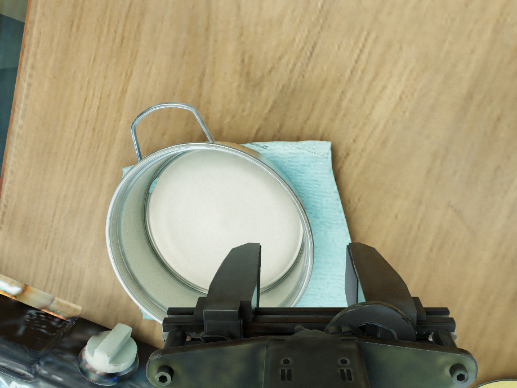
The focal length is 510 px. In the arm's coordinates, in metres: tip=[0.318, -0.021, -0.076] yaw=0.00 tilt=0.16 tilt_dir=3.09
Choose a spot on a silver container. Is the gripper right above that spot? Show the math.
Silver container: at (215, 184)
Where the gripper would land: (308, 250)
Gap right in the picture ≈ -0.051 m
Gap up in the picture ≈ 0.021 m
Picture right, in the arm's axes = (cos(yaw), sin(yaw)) = (cos(0.00), sin(0.00)) = (1.000, 0.000)
Picture up, in the arm's axes = (-sin(yaw), cos(yaw)) = (0.000, 1.000)
Move = gap right × picture right + gap up × picture up = -0.051 × (1.000, 0.000) + 0.021 × (0.000, 1.000) = (-0.051, 0.021) m
Goal = tip + move = (0.318, -0.021) + (-0.051, 0.021) = (0.267, 0.000) m
Length of the move = √((-0.051)² + 0.021²) = 0.055 m
Lined up (within 0.02 m)? 0.055 ≥ 0.02, so no
